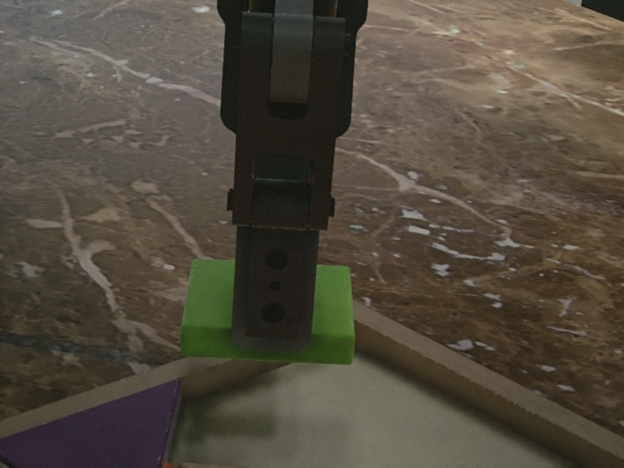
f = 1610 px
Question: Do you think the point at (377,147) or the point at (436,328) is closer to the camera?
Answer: The point at (436,328).

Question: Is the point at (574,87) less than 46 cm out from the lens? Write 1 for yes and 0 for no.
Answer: 0

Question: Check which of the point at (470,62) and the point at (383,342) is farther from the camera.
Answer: The point at (470,62).

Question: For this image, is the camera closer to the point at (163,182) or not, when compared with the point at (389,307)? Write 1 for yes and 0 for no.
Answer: 0

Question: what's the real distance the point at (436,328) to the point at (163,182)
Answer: ~15.8 cm.

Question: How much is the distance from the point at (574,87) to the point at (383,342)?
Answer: ~34.0 cm.

